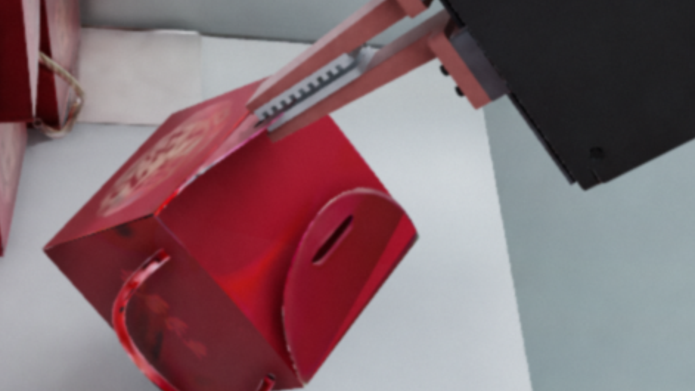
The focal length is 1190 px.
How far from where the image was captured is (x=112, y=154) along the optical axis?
66.3cm

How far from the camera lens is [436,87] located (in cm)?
73.7

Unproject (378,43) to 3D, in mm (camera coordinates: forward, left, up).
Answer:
(759, -20, 96)

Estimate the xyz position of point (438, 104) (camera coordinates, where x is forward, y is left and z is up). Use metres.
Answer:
(0.727, -0.056, 0.056)

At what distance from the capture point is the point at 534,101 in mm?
354

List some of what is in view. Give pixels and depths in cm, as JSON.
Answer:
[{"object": "red gift box", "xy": [264, 236], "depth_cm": 43.8}]

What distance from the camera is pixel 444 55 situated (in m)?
0.357

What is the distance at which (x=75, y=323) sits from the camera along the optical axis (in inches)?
22.88

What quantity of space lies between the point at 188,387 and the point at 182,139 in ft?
0.335

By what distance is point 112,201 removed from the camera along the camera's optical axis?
463 millimetres

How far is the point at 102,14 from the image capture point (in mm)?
733

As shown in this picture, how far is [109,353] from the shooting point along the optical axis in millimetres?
572
